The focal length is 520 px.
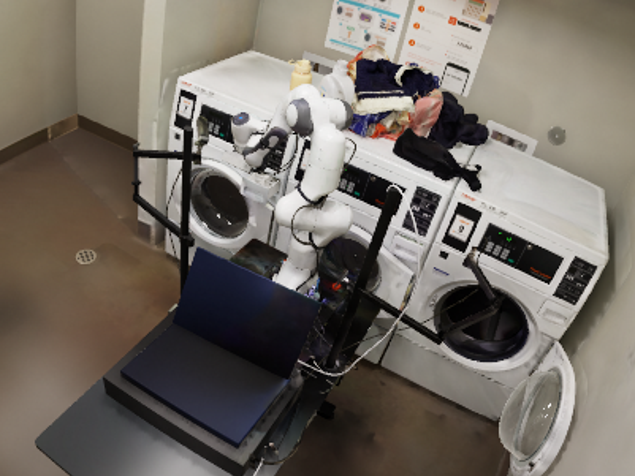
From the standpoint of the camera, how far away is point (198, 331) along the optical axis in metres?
1.519

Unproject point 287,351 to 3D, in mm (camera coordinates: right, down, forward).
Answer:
(-84, 321, 1447)

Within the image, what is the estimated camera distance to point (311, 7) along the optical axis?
265.9cm

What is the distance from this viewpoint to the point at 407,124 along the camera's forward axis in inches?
86.35

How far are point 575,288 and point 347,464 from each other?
1254 mm

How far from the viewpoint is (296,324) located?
56.16 inches

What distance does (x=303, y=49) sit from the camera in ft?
9.239

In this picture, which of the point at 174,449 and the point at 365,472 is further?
the point at 365,472

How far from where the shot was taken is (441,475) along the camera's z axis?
225.1 centimetres

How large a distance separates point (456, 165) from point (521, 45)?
2.611ft

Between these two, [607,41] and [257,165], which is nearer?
[257,165]

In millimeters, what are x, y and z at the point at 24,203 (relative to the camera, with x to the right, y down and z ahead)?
(-1961, -221, 3120)

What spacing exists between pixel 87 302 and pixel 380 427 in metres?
1.661

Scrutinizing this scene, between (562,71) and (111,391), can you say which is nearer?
(111,391)

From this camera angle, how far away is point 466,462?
7.628 feet

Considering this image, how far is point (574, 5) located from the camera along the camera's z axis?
82.07 inches

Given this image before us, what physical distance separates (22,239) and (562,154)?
3140 mm
